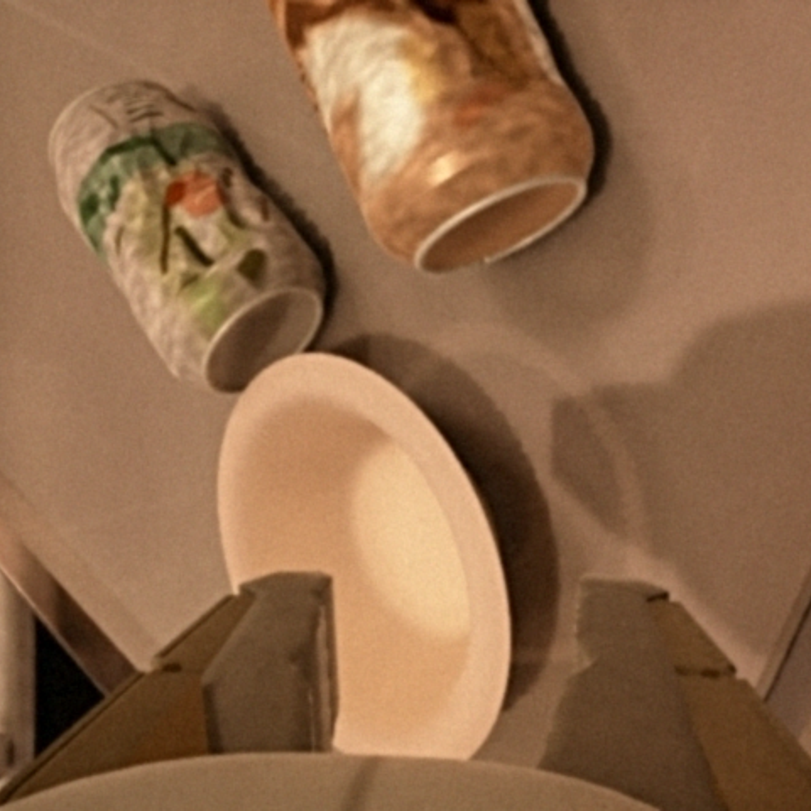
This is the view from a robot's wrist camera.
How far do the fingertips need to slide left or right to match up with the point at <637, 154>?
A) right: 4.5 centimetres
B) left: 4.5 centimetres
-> A
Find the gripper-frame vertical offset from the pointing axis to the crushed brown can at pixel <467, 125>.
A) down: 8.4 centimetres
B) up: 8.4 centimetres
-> B
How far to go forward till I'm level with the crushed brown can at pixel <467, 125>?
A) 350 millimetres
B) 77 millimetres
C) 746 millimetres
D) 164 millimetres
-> B
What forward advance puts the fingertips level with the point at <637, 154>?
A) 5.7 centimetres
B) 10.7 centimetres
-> B
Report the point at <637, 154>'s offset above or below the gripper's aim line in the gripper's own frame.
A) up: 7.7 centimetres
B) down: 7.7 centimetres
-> A
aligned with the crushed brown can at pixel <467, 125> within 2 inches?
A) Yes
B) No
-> B
